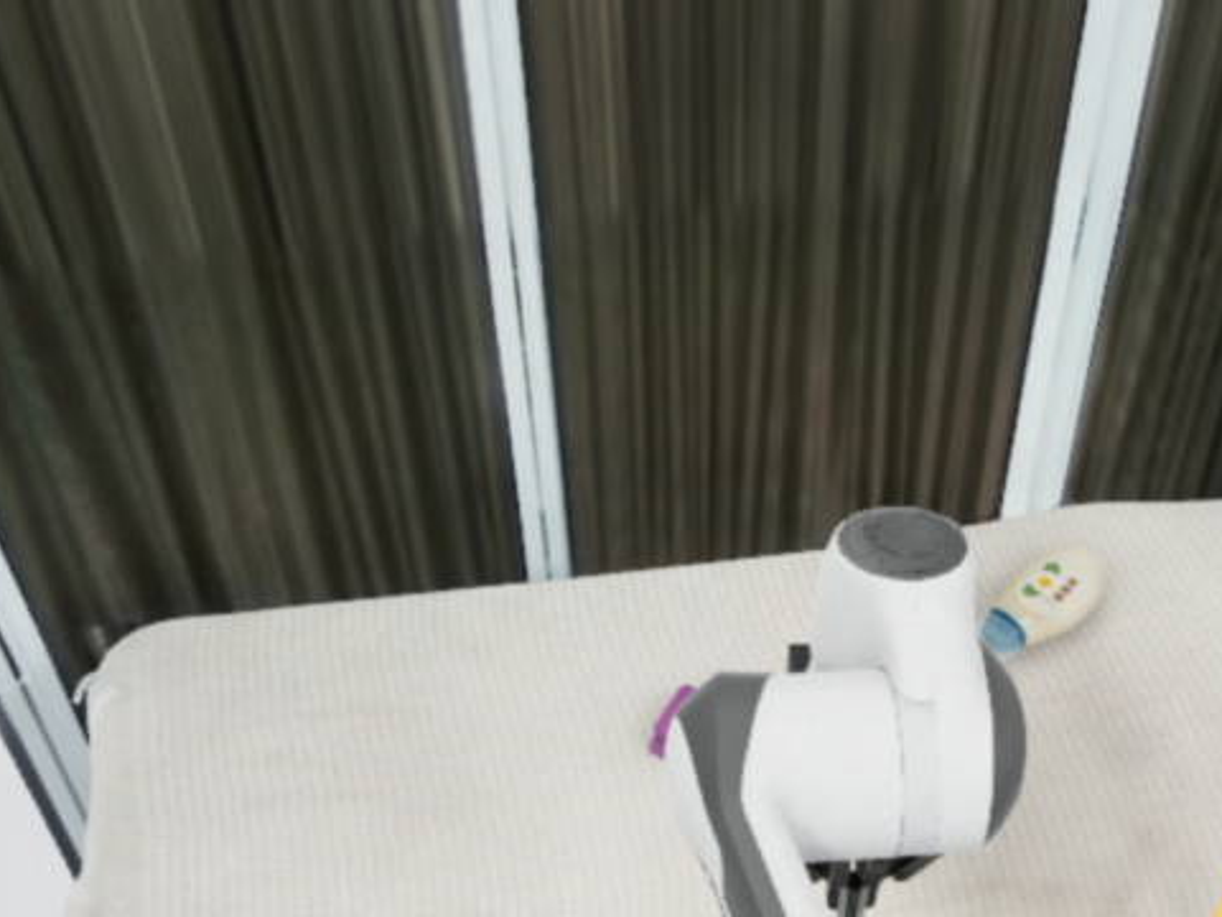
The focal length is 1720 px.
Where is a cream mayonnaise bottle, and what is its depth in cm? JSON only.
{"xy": [1029, 602], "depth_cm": 164.3}
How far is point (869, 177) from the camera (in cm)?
175.6
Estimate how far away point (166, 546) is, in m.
1.805
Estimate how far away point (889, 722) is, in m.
0.852
